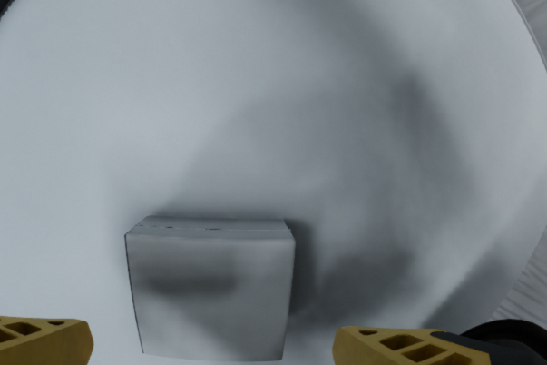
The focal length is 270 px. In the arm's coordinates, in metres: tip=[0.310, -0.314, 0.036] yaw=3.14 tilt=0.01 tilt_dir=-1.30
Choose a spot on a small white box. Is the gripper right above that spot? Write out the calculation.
Small white box: pixel (246, 277)
Where the gripper would land: (214, 309)
Gap right in the image ≈ 0.014 m
Gap up in the image ≈ 0.018 m
Image right, in the arm's axes = (cos(yaw), sin(yaw)) = (cos(3.14), sin(3.14)) = (-1.000, 0.002)
Image up, in the arm's axes = (-sin(yaw), cos(yaw)) = (-0.002, -1.000)
Move = gap right × image right + gap up × image up = 0.014 × (-1.000, 0.002) + 0.018 × (-0.002, -1.000) = (-0.014, -0.018) m
Goal = tip + move = (0.310, -0.314) + (-0.014, -0.018) = (0.296, -0.332) m
Length of the move = √((-0.014)² + (-0.018)²) = 0.023 m
Lined up (within 0.02 m)? 0.023 ≥ 0.02, so no
